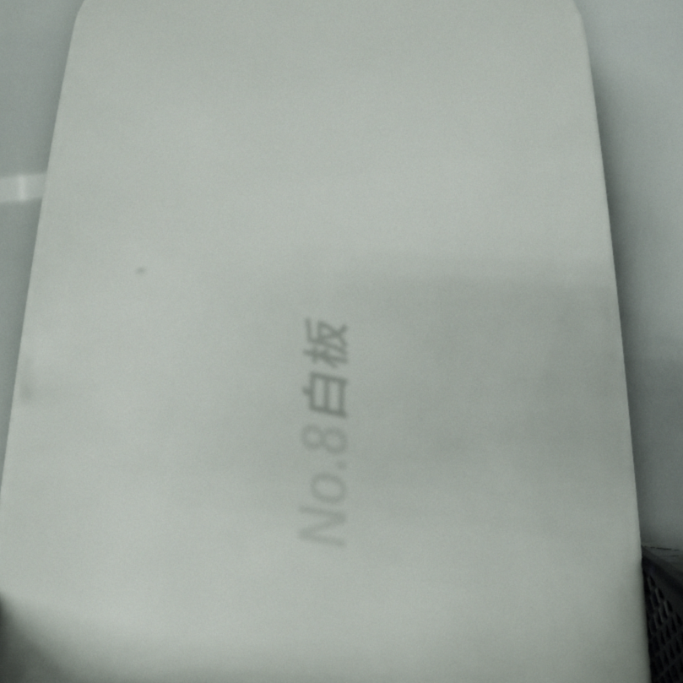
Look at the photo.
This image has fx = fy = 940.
Query: Report the depth value at the point at [78, 389].
a. 4 cm
b. 9 cm
Result: b.
Query: Say the depth of the point at [388, 105].
a. 15 cm
b. 10 cm
Result: b.
Query: From this vantage point, how far off is the point at [470, 35]?
a. 15 cm
b. 22 cm
c. 11 cm
Result: c.
Query: Any idea how far the point at [78, 389] is from the point at [470, 35]?
a. 4 cm
b. 6 cm
Result: b.
Query: What distance is the point at [506, 292] from the camera at?
a. 9 cm
b. 17 cm
Result: a.
Query: Say which is more distant from the camera: the point at [594, 621] or the point at [385, 29].
a. the point at [594, 621]
b. the point at [385, 29]
Result: b.
Query: How far from the camera would you say the point at [189, 204] is?
a. 21 cm
b. 10 cm
c. 100 cm
d. 46 cm
Result: b.
Query: What's the length of the vector from the point at [189, 204] to the point at [594, 621]?
a. 3 cm
b. 6 cm
Result: b.
